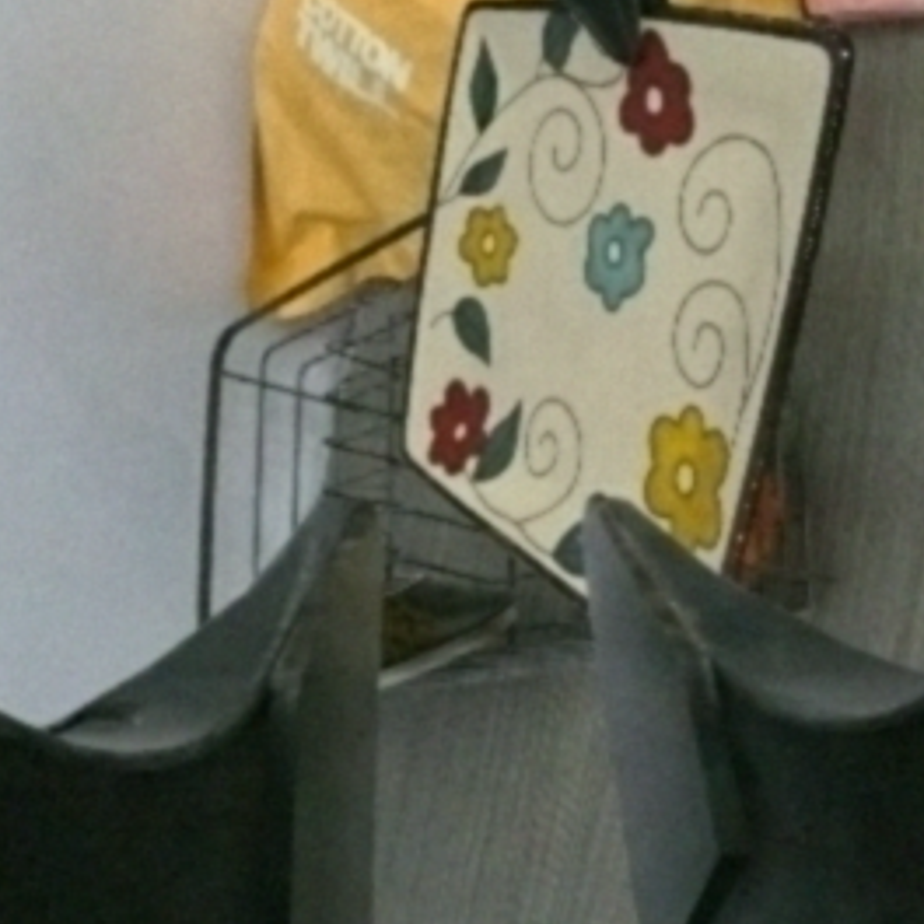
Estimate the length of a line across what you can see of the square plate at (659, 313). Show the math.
True span ≈ 21.4 cm
Opposite edges: (557, 591), (663, 4)
Apparent span = sqrt((663 - 557)^2 + (591 - 4)^2) = 596 px
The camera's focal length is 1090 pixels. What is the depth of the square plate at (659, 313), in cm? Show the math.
Depth = focal length * true span / apparent span = 1090 * 21.4 / 596 = 39.1 cm
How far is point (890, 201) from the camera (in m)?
0.512
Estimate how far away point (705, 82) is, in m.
0.330
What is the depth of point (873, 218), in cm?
51.8
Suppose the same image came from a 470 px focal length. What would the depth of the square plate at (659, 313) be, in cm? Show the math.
Depth = focal length * true span / apparent span = 470 * 21.4 / 596 = 16.9 cm
